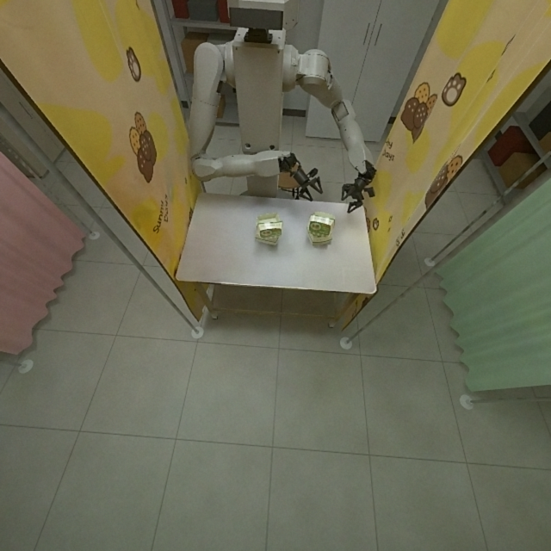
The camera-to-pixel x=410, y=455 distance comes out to 5 feet.
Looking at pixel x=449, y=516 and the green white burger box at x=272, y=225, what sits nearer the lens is the green white burger box at x=272, y=225.
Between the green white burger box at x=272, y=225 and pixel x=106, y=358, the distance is 5 feet.
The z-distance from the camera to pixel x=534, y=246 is 4 feet.
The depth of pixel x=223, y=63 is 3 feet.
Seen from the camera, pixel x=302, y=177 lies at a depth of 4 feet.
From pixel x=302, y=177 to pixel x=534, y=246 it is 4 feet.
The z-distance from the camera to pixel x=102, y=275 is 7 feet.
